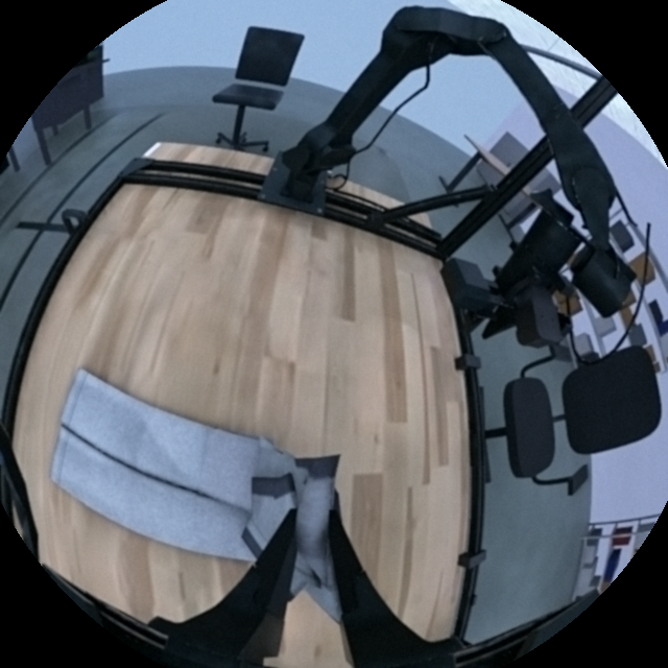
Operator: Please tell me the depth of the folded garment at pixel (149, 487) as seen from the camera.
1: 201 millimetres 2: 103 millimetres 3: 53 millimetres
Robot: 1
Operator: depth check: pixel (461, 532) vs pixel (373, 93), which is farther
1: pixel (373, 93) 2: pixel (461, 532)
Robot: 2
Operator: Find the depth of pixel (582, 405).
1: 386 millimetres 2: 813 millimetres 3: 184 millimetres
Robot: 2
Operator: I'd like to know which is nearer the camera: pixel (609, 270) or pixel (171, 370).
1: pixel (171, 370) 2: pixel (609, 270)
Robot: 2
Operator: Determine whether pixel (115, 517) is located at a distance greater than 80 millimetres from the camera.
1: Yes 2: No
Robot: 1
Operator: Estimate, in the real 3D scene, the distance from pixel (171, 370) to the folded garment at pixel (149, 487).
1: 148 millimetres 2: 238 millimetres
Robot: 1
